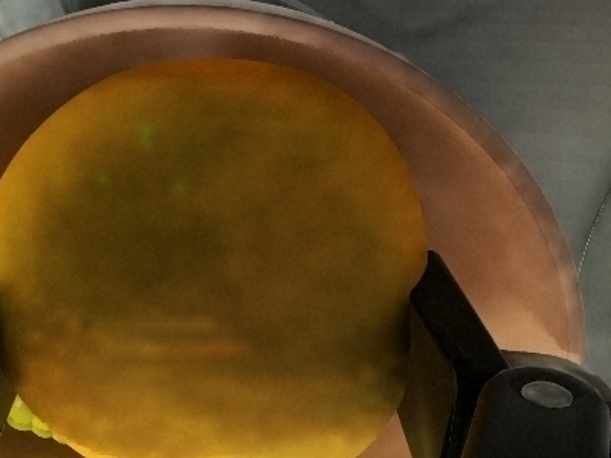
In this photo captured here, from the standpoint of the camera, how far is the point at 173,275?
0.09 meters

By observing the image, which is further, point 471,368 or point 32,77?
point 32,77

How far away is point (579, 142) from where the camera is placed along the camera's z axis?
0.20 meters

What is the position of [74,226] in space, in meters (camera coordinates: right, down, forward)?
(-0.027, 0.000, 0.094)

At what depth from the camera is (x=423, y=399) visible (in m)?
0.10

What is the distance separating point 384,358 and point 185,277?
0.098ft

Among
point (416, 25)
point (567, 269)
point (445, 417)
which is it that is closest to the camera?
point (445, 417)

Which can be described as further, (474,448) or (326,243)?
(326,243)

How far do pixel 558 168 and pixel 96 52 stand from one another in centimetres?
11.7

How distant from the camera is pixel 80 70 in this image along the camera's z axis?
0.14 m

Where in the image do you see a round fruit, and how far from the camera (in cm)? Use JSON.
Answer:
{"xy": [179, 202], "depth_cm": 9.3}

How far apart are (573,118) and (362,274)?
114mm

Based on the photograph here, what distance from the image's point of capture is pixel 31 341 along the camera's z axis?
0.316ft

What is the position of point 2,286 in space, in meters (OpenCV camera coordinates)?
(-0.038, 0.007, 0.100)

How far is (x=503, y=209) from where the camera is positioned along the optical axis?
0.13 m

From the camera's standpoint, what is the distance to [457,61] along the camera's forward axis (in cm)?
18.9

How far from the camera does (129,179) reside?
9.4cm
